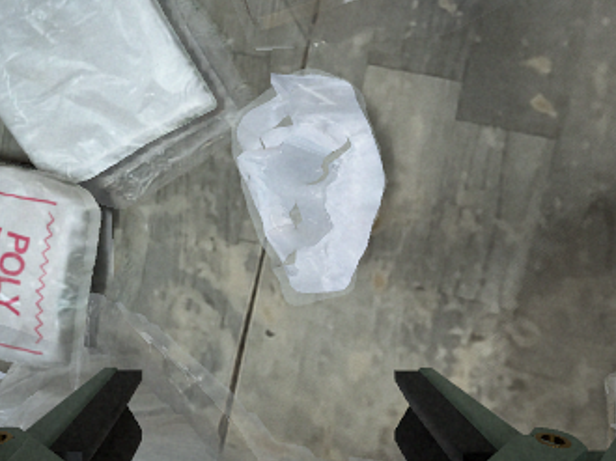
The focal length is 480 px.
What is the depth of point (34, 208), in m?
0.400
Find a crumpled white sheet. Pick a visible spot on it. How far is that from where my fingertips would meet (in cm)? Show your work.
Where the fingertips would meet: at (267, 387), depth ≈ 16.1 cm
Crumpled white sheet: at (327, 181), depth ≈ 31.4 cm
Forward = object depth − fingertip depth = 31.4 − 16.1 = 15.3 cm
Right of the fingertips ≈ 4.2 cm
Down from the fingertips ≈ -7.6 cm
Total distance = √(forward² + right² + down²) = √(15.3² + 4.2² + (-7.6)²) = 17.6 cm
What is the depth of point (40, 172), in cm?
41.5
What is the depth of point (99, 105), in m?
0.417
